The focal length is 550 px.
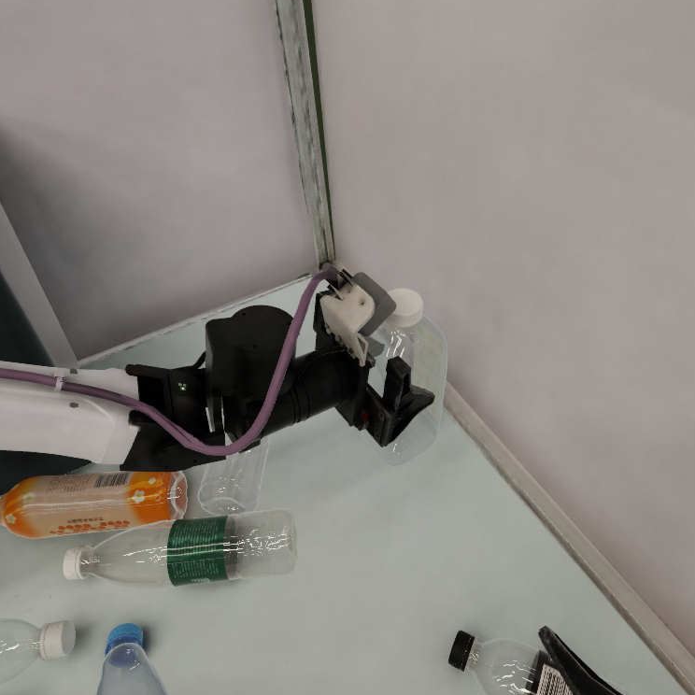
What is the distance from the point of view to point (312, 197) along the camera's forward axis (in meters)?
0.849

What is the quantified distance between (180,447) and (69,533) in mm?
262

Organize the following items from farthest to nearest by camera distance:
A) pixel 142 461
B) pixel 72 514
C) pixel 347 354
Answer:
pixel 72 514 > pixel 347 354 > pixel 142 461

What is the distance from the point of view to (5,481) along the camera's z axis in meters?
0.638

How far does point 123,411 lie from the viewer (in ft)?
1.379

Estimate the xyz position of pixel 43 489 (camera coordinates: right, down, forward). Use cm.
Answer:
(-32.0, 15.0, 59.7)

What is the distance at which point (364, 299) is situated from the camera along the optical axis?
461 millimetres

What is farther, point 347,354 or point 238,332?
point 347,354

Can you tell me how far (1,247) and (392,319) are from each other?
0.378m

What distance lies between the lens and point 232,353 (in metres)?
0.420

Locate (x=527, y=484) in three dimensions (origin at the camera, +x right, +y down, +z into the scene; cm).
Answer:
(21.7, 16.4, 65.3)

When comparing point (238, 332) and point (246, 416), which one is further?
point (246, 416)

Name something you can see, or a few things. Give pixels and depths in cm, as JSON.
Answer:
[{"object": "clear plastic bottle", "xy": [120, 560], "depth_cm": 54.7}]

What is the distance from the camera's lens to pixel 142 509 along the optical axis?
1.919 feet

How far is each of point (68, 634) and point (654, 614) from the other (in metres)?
0.572

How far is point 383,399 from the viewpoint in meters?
0.518

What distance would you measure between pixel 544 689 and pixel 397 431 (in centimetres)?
25.0

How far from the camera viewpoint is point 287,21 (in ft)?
2.168
